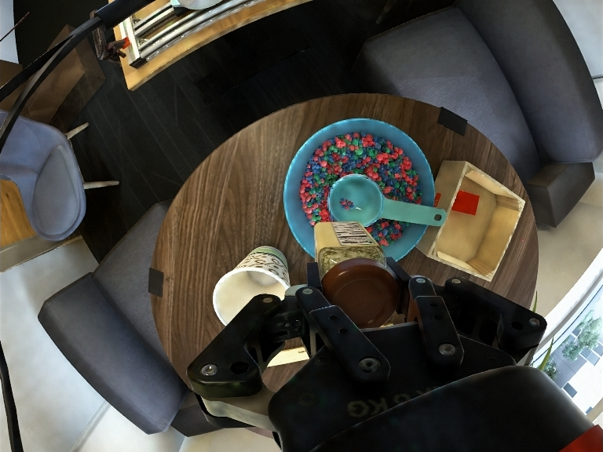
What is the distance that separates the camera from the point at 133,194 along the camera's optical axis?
1392mm

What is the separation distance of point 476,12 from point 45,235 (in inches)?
96.79

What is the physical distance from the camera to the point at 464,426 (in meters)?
0.02

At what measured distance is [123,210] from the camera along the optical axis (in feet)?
4.65

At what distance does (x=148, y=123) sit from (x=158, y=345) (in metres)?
1.27

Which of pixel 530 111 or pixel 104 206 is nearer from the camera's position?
pixel 530 111

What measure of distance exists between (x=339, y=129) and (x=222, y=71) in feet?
3.83

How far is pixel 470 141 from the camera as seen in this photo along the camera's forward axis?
321 mm

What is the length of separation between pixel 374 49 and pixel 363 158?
2.748 feet

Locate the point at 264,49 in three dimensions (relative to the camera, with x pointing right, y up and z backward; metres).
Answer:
(-0.182, 0.879, -1.088)

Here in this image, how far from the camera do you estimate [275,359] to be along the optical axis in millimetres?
408

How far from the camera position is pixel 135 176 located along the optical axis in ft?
4.48

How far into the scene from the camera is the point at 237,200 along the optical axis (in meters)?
0.35

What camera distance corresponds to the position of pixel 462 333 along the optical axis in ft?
0.34

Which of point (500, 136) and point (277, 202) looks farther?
point (500, 136)

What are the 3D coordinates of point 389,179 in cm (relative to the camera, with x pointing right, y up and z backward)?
(10.3, 5.5, -29.0)

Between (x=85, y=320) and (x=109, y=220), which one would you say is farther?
(x=109, y=220)
